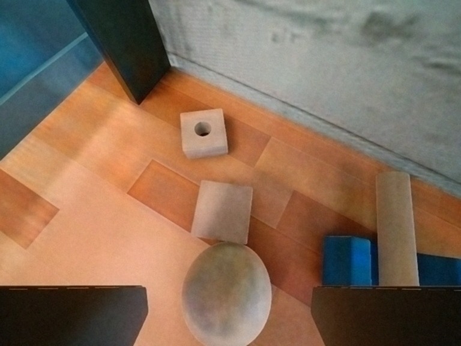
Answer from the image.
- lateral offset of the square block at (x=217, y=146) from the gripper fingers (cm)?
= left: 0.8
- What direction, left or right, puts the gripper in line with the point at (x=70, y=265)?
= left
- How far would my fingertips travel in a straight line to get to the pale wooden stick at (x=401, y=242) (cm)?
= 9.1
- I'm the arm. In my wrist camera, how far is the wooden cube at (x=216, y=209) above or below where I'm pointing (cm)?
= up: 2.3
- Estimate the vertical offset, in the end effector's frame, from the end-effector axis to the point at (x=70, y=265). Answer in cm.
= down: 1.9
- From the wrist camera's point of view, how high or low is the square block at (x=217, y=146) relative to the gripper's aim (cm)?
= up: 5.2
